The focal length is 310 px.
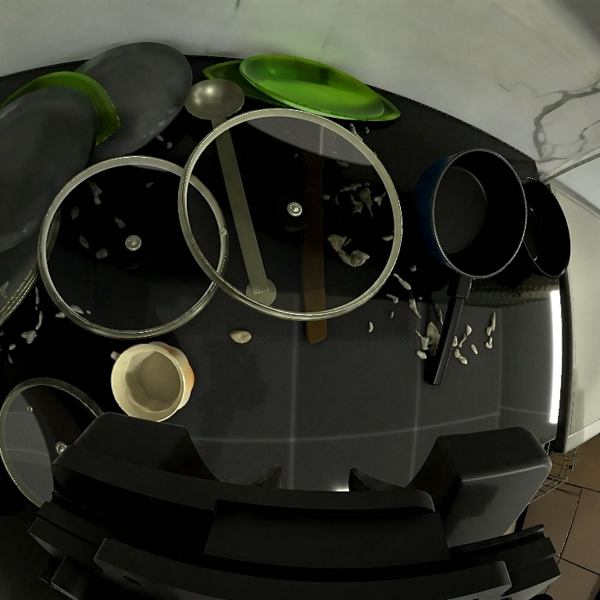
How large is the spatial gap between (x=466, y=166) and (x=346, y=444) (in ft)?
1.219

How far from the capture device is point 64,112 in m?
0.250

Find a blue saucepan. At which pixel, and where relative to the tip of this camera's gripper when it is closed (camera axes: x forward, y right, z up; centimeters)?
(452, 227), offset (22.3, 19.0, 18.2)

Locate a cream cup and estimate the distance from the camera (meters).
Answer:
(158, 378), 0.272 meters

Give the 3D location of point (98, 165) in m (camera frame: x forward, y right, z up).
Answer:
(0.237, -0.194, 0.130)

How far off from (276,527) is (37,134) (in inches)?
17.12

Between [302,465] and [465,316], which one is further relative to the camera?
[465,316]

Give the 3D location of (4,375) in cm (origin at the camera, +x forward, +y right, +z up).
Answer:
(23.1, -33.2, -8.5)

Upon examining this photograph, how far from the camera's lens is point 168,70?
0.991 ft

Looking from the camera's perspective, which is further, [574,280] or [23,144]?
[574,280]

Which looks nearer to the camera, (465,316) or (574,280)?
(465,316)

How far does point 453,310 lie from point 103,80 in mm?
544

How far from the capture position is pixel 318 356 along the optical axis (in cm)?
31.8

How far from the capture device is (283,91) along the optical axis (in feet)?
1.039

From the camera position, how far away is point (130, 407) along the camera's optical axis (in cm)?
21.2

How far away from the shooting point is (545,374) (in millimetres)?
404

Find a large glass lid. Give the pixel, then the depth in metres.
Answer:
[308,199], 0.312 metres

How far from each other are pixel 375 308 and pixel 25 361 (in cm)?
39.9

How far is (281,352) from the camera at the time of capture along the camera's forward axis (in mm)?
310

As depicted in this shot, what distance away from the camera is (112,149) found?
28.2cm
